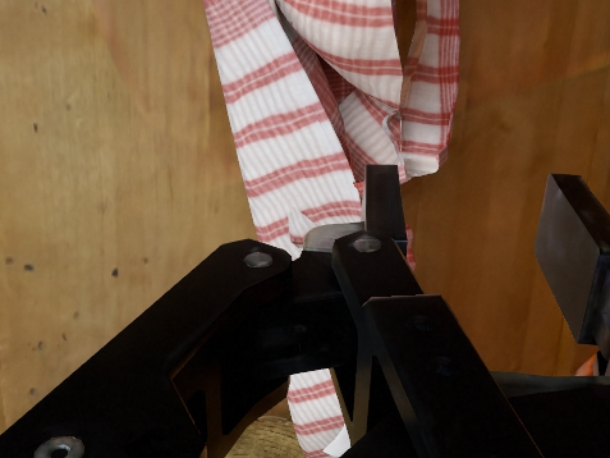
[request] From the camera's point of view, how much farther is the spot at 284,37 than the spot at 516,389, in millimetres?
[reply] 270
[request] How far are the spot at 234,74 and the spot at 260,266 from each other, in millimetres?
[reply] 285
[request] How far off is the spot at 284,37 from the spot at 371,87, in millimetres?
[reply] 53
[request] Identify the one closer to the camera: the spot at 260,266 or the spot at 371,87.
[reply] spot at 260,266
